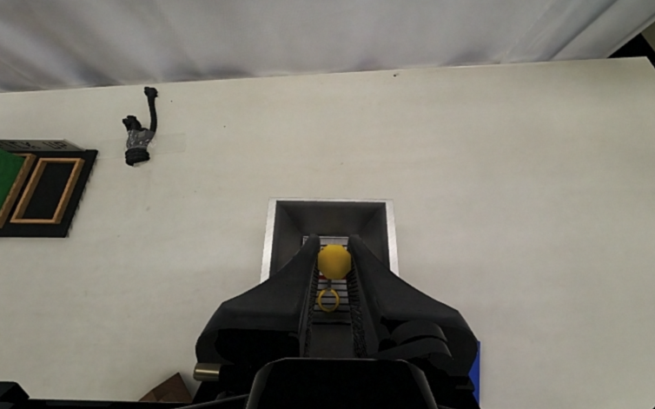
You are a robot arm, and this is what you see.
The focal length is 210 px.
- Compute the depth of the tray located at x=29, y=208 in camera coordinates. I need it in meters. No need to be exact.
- The tray located at x=29, y=208 sits about 0.27 m away.
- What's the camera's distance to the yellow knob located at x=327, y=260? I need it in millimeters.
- It's roughly 95 mm from the lens.
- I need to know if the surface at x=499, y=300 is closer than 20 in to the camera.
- Yes
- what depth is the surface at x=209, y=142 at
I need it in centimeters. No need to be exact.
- That's 31 cm.
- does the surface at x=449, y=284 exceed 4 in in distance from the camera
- Yes
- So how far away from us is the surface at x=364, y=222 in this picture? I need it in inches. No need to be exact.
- It's roughly 8 in from the lens.
